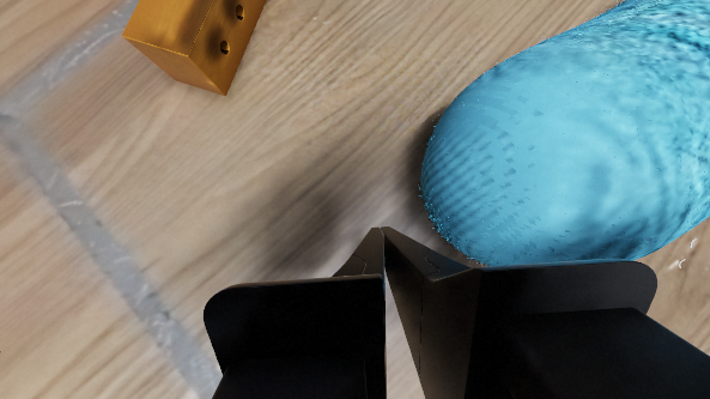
Q1. Estimate the camera's range to the point at (273, 19).
A: 0.175 metres
B: 0.277 metres
A1. A

Q2. Along the viewing direction, how far away is the point at (189, 187)?
A: 0.158 metres
B: 0.101 metres
C: 0.248 metres
A2. A

Q3. How far do you reckon the point at (277, 134) is from the point at (273, 19)?
A: 0.092 metres
B: 0.168 metres
C: 0.050 metres
A3. A

Q4. Find the depth of the point at (683, 268).
A: 0.150 metres
B: 0.321 metres
A4. A

Q5. Identify whichever of the point at (541, 215) and the point at (297, 263) lies farther from the camera.
A: the point at (297, 263)
B: the point at (541, 215)
A5. A

